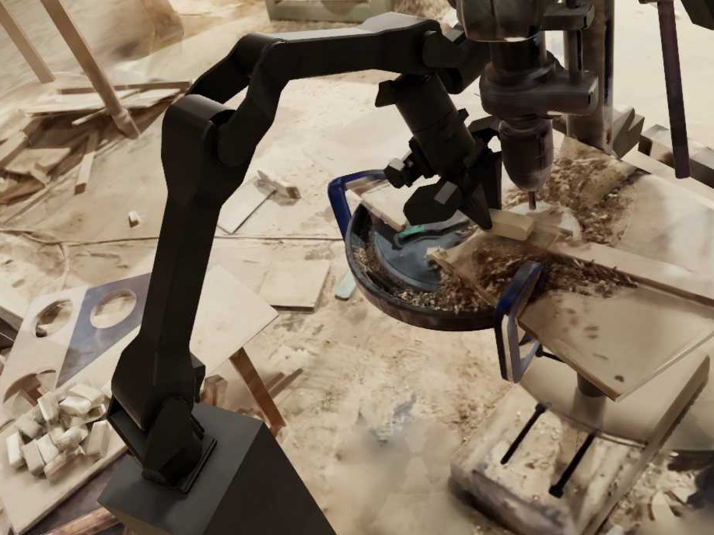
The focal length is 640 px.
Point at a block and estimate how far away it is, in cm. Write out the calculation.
Pixel: (99, 428)
Edges: (95, 459), (103, 420)
Span in the image = sqrt((103 - 95)**2 + (459 - 420)**2) = 40 px
Physical span ~ 6.2 cm
Distance from the camera = focal length * physical span / span in the image = 640 * 6.2 / 40 = 99.2 cm
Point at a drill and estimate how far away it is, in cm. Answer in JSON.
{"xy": [531, 107], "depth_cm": 61.3}
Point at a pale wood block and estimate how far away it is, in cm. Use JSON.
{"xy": [516, 225], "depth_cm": 75.6}
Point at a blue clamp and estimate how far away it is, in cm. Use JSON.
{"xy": [508, 345], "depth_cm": 71.5}
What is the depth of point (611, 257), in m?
0.707
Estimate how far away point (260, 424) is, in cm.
69.6
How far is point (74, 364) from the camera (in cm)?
120.3
